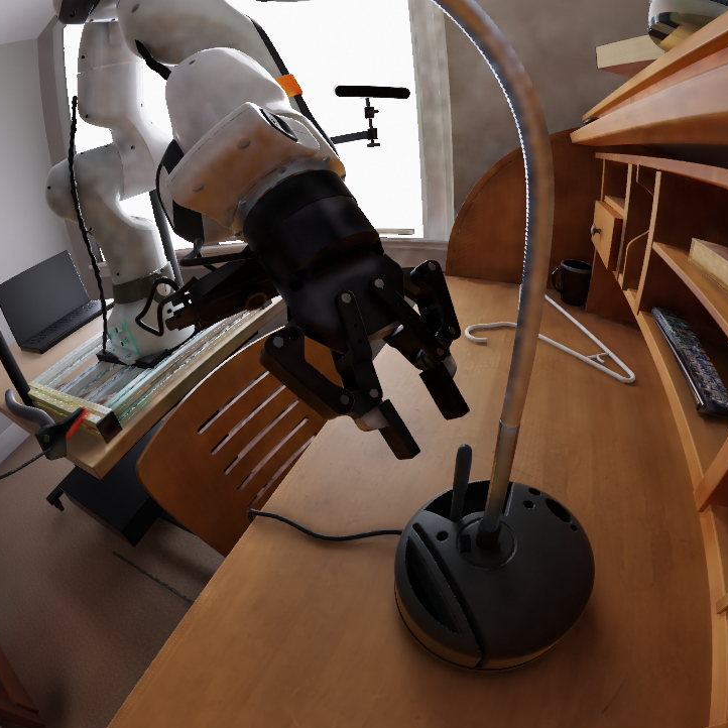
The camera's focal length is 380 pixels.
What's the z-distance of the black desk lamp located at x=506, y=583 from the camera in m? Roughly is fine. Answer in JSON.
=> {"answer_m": 0.21}
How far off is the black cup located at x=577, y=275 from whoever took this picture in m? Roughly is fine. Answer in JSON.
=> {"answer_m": 0.68}
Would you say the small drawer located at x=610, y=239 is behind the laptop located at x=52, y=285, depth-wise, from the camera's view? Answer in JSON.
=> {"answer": false}
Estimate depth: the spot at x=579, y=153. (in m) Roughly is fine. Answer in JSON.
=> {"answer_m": 0.62}
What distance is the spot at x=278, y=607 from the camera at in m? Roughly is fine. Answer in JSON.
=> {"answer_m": 0.28}
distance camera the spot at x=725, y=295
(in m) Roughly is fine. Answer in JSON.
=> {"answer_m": 0.19}
